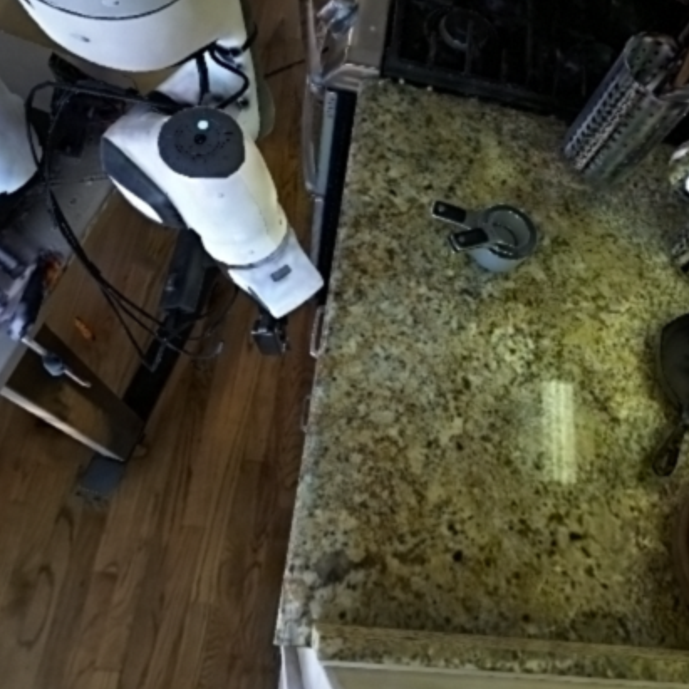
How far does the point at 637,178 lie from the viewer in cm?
84.3

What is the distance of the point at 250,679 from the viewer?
1370mm

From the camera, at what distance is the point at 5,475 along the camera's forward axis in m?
1.474

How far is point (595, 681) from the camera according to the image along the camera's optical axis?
1.653 ft

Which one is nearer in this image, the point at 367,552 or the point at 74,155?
the point at 367,552

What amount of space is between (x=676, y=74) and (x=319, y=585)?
779 mm

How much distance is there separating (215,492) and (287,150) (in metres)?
1.102

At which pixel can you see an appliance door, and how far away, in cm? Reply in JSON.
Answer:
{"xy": [329, 146], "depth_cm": 101.7}

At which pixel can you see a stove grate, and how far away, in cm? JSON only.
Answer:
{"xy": [403, 67], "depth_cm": 83.7}

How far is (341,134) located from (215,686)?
124.3 centimetres

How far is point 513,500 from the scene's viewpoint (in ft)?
2.148

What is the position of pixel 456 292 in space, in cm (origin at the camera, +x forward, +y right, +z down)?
(74.0, 15.3, -7.1)

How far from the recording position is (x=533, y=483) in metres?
0.664

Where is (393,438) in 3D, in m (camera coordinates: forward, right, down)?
(0.666, 0.060, 0.109)

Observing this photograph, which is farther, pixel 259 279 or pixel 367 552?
pixel 367 552

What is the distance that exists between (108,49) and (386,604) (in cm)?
55.1

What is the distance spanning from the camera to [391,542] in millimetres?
627

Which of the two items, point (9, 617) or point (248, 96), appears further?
point (9, 617)

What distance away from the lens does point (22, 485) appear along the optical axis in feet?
4.820
